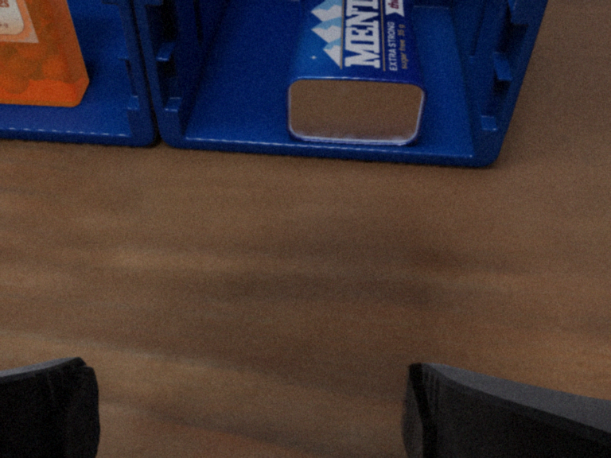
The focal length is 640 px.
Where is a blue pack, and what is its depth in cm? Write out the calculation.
Position in the image: (385, 87)
Edge pixels: (287, 73), (424, 73)
Size in the image = 424 - 287 = 137 px
Real size ~ 3.7 cm
Depth = focal length * real size / size in the image = 640 * 3.7 / 137 = 17.3 cm
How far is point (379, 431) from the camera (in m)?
0.136
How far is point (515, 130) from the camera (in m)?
0.198
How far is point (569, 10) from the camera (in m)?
0.241
